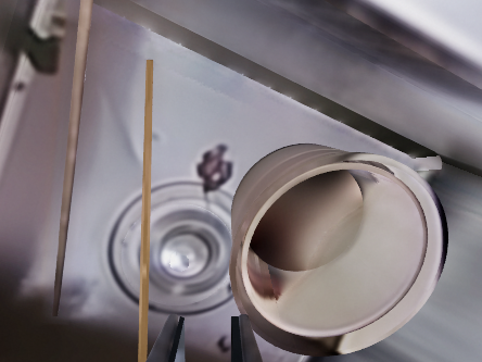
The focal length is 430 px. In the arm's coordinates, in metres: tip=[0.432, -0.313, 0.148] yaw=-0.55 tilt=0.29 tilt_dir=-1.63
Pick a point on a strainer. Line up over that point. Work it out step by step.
Strainer: at (175, 275)
Going straight down, the gripper lands at: (187, 211)
Error right in the image: about -0.011 m
Error up in the image: about -0.051 m
Image right, in the arm's axes = (cos(yaw), sin(yaw)) = (cos(-0.55), sin(-0.55)) = (0.853, -0.523)
Image up, in the arm's axes = (-sin(yaw), cos(yaw)) = (0.523, 0.853)
Move = error right * image right + error up * image up = -0.011 * (0.853, -0.523) + (-0.051) * (0.523, 0.853) = (-0.036, -0.038) m
Goal = tip + move = (0.432, -0.313) + (-0.036, -0.038) = (0.396, -0.351) m
Length of the move = sqrt((-0.036)^2 + (-0.038)^2) = 0.052 m
Lined up before the move (within 0.02 m)? 0.052 >= 0.02, so no
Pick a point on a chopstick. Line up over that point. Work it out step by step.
Chopstick: at (70, 166)
Going straight down, the gripper lands at: (187, 211)
Error right in the image: about -0.075 m
Error up in the image: about 0.037 m
Image right, in the arm's axes = (cos(yaw), sin(yaw)) = (cos(-0.55), sin(-0.55)) = (0.853, -0.523)
Image up, in the arm's axes = (-sin(yaw), cos(yaw)) = (0.523, 0.853)
Move = error right * image right + error up * image up = -0.075 * (0.853, -0.523) + 0.037 * (0.523, 0.853) = (-0.045, 0.071) m
Goal = tip + move = (0.432, -0.313) + (-0.045, 0.071) = (0.387, -0.242) m
Length of the move = sqrt((-0.045)^2 + 0.071^2) = 0.084 m
Lined up before the move (within 0.02 m)? 0.084 >= 0.02, so no
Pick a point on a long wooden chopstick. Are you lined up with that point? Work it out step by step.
Long wooden chopstick: at (143, 259)
Going straight down, the gripper lands at: (187, 211)
Error right in the image: about -0.033 m
Error up in the image: about -0.033 m
Image right, in the arm's axes = (cos(yaw), sin(yaw)) = (cos(-0.55), sin(-0.55)) = (0.853, -0.523)
Image up, in the arm's axes = (-sin(yaw), cos(yaw)) = (0.523, 0.853)
Move = error right * image right + error up * image up = -0.033 * (0.853, -0.523) + (-0.033) * (0.523, 0.853) = (-0.045, -0.011) m
Goal = tip + move = (0.432, -0.313) + (-0.045, -0.011) = (0.387, -0.324) m
Length of the move = sqrt((-0.045)^2 + (-0.011)^2) = 0.046 m
Lined up (within 0.02 m)? 0.046 >= 0.02, so no
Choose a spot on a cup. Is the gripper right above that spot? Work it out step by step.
Cup: at (265, 171)
Going straight down, the gripper lands at: (187, 211)
Error right in the image: about 0.047 m
Error up in the image: about 0.038 m
Image right, in the arm's axes = (cos(yaw), sin(yaw)) = (cos(-0.55), sin(-0.55)) = (0.853, -0.523)
Image up, in the arm's axes = (-sin(yaw), cos(yaw)) = (0.523, 0.853)
Move = error right * image right + error up * image up = 0.047 * (0.853, -0.523) + 0.038 * (0.523, 0.853) = (0.060, 0.008) m
Goal = tip + move = (0.432, -0.313) + (0.060, 0.008) = (0.492, -0.305) m
Length of the move = sqrt(0.060^2 + 0.008^2) = 0.061 m
Lined up (within 0.02 m)? 0.061 >= 0.02, so no
